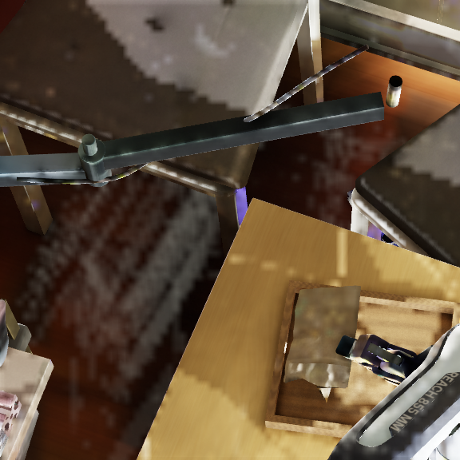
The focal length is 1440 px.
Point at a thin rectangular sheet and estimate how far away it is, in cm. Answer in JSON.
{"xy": [330, 308], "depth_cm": 157.0}
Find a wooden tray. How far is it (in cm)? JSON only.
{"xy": [277, 366], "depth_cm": 161.2}
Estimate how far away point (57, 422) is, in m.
2.36
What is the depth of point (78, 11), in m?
2.11
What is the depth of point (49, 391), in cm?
238.0
